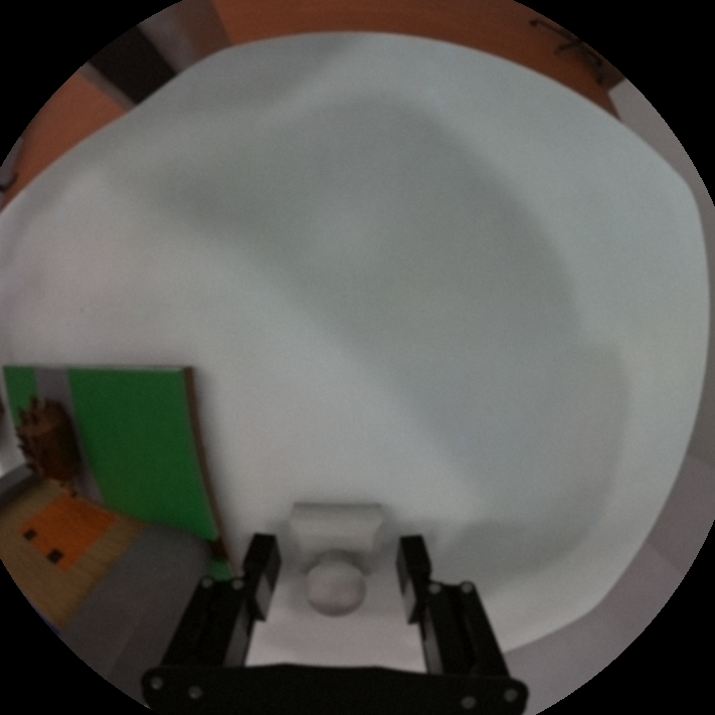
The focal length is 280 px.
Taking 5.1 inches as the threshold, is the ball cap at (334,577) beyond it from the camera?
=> No.
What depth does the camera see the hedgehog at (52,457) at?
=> 2.5 inches.
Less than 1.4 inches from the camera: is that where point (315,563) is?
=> No.
